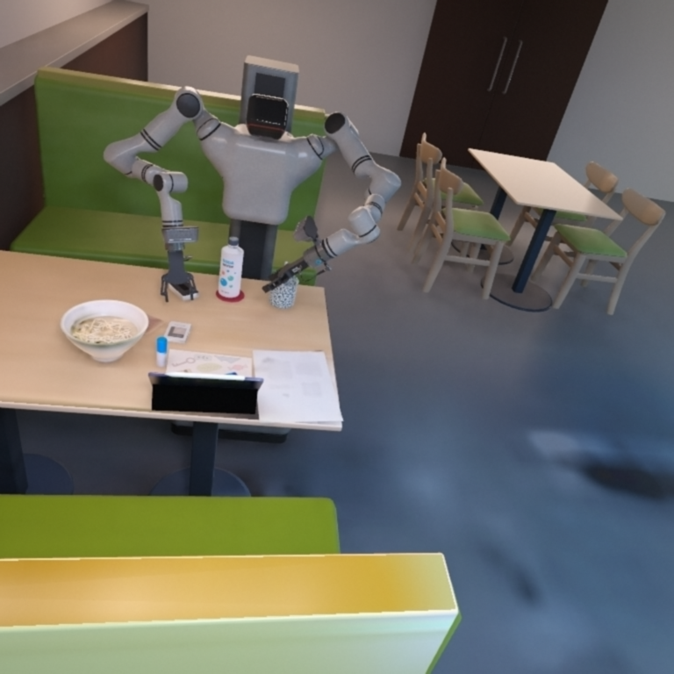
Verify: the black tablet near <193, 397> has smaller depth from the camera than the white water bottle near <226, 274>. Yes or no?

Yes

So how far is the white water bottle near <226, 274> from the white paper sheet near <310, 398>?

0.53 meters

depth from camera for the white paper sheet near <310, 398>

1.48 meters

